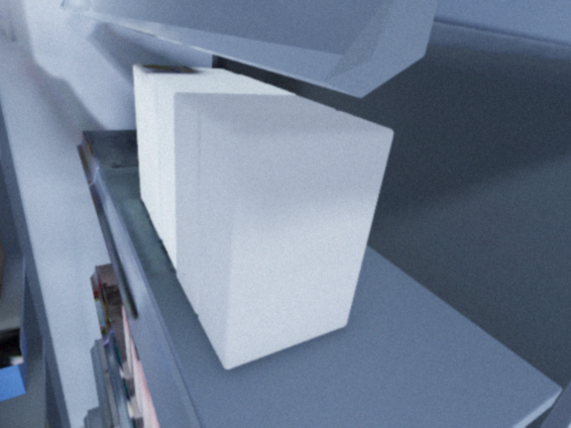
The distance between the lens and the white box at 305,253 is 28.8 cm.
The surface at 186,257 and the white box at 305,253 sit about 12.9 cm from each other.
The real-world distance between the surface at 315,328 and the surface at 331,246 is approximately 8.9 cm.
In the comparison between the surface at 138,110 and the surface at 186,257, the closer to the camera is the surface at 186,257.
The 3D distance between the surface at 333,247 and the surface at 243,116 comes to 12.5 cm.
